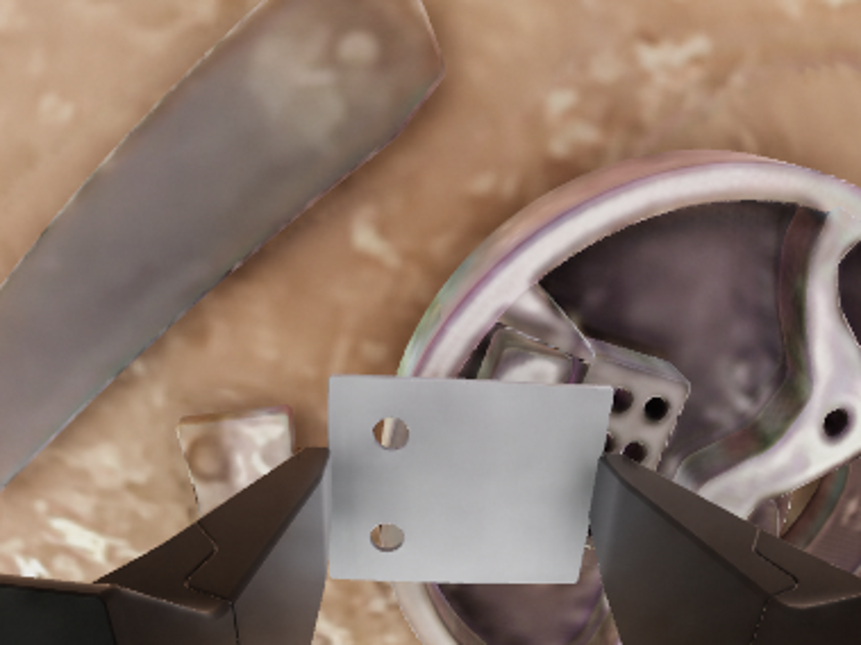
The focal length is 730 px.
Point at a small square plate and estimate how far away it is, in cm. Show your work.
Position in the image: (523, 503)
Endpoints: (331, 476), (592, 486)
Apparent size = √((592 − 331)² + (486 − 476)²) = 261 px
Physical size ≈ 4.1 cm
Distance = focal length × physical size ÷ apparent size = 730 × 4.1 ÷ 261 = 11.5 cm
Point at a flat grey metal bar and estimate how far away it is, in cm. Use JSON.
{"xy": [42, 362], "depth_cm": 14.8}
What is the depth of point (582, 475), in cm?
11.3
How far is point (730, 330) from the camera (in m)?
0.145
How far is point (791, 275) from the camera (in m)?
0.135
